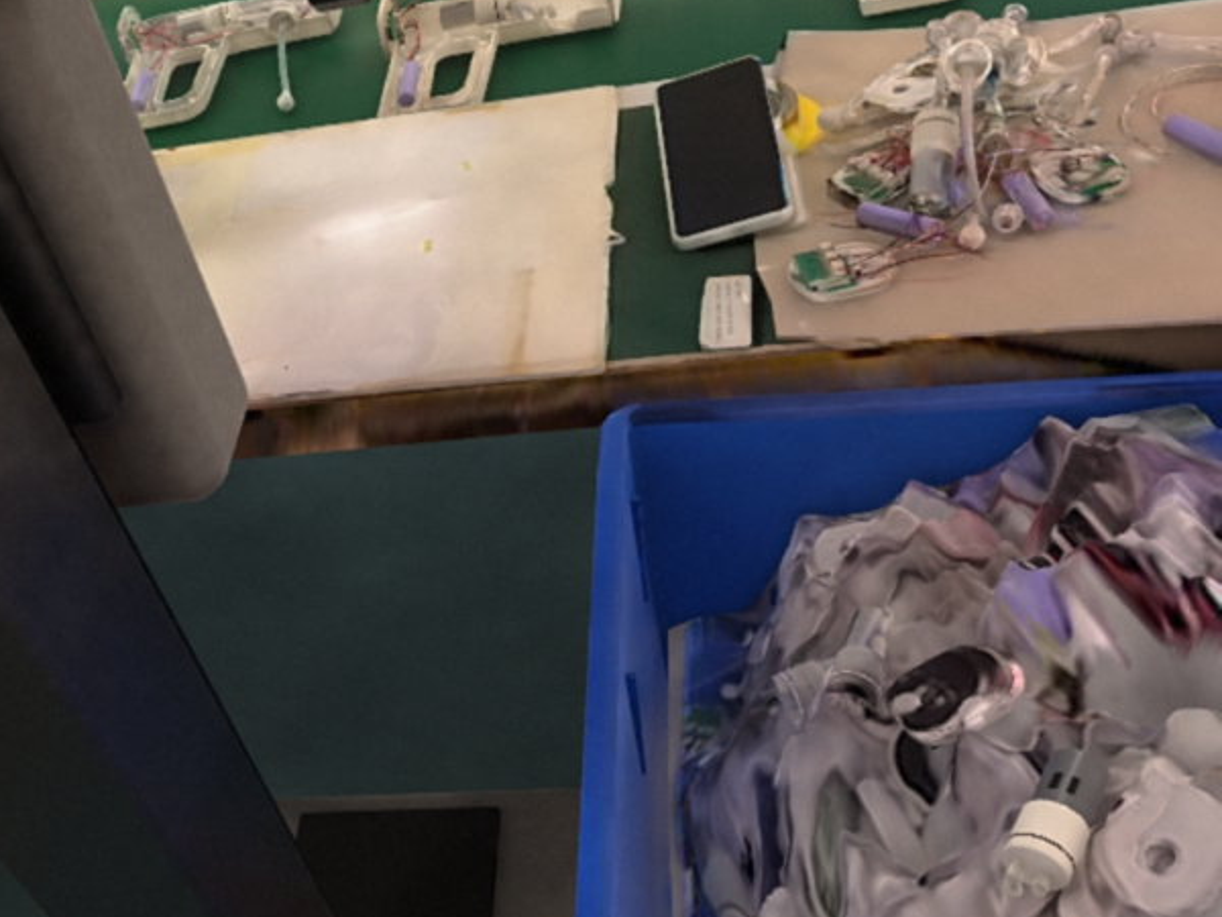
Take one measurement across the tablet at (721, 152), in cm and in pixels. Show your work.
Physical size ≈ 7.6 cm
Edge pixels: (662, 165), (777, 140)
Apparent size = √((777 - 662)² + (165 - 140)²) = 118 px
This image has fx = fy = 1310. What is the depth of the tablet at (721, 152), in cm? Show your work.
Depth = focal length · physical size / apparent size = 1310 · 7.6 / 118 = 84.4 cm
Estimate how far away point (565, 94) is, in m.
1.011
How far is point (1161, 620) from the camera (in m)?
0.634
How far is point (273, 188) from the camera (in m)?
1.006
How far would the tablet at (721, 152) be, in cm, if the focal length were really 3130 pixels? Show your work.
Depth = focal length · physical size / apparent size = 3130 · 7.6 / 118 = 201.6 cm
